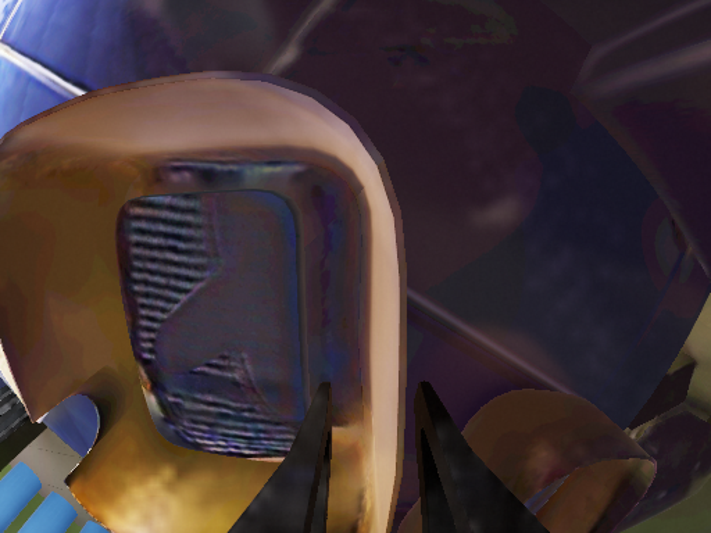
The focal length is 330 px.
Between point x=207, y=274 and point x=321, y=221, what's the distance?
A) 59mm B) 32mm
A) 59mm

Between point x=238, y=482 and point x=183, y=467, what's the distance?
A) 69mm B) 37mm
B) 37mm

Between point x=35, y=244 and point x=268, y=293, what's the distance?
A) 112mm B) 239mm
A) 112mm

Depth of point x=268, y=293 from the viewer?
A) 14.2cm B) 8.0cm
A) 14.2cm

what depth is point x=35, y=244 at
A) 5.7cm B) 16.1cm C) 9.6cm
C) 9.6cm

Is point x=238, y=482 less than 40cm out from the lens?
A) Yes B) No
A) Yes

